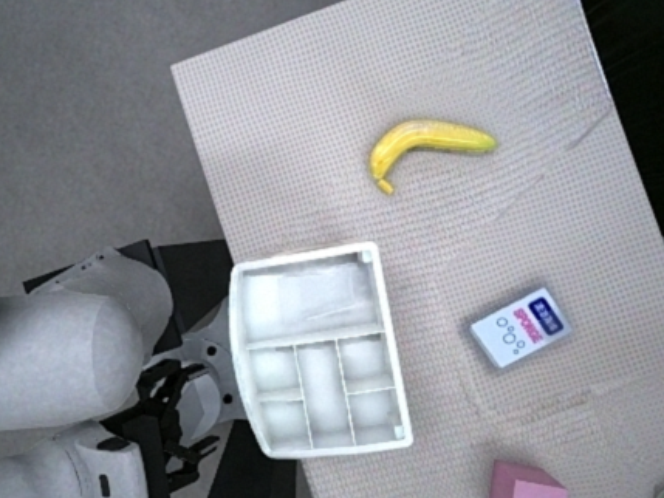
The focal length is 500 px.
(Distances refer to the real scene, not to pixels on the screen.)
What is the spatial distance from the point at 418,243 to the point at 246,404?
1.179 feet

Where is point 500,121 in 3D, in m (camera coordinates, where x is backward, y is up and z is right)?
(-0.768, 0.190, 0.244)

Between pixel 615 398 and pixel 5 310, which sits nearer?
pixel 5 310

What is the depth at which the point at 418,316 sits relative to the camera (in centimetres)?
77.1

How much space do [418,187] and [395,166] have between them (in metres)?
0.047

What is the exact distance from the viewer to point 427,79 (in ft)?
2.488

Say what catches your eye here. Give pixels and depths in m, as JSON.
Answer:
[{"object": "white sponge pack", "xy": [519, 341], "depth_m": 0.759}, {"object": "yellow banana", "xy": [386, 158], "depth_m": 0.726}]

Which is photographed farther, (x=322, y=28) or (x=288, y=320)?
(x=322, y=28)

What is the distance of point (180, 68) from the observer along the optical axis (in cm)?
73.2

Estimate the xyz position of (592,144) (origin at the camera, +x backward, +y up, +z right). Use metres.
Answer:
(-0.778, 0.155, 0.372)

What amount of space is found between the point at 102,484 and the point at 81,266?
364mm

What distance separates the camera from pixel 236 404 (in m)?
1.279

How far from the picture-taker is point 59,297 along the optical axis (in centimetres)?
38.6

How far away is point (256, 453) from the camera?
116.0 centimetres

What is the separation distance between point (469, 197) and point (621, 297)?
10.13 inches

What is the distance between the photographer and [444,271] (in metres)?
0.771

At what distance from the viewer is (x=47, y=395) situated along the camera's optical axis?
35.4 cm

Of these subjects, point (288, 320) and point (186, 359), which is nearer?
point (288, 320)
